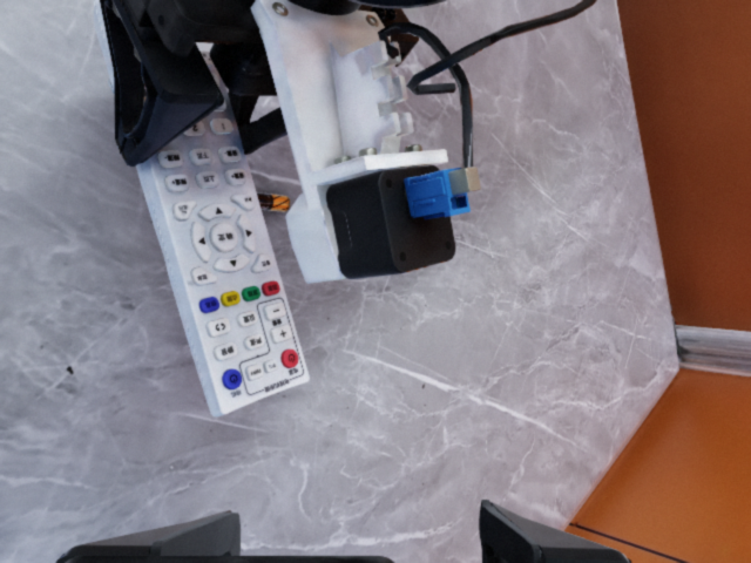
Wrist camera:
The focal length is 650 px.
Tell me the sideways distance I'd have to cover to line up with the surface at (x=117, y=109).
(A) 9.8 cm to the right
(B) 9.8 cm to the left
B
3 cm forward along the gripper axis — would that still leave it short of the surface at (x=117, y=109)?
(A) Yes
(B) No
A
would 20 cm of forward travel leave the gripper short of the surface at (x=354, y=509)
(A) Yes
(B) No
A
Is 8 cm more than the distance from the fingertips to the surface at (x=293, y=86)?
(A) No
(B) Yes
A
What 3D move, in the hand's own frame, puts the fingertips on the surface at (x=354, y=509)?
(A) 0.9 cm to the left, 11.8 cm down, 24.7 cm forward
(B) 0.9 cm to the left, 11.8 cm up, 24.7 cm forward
A
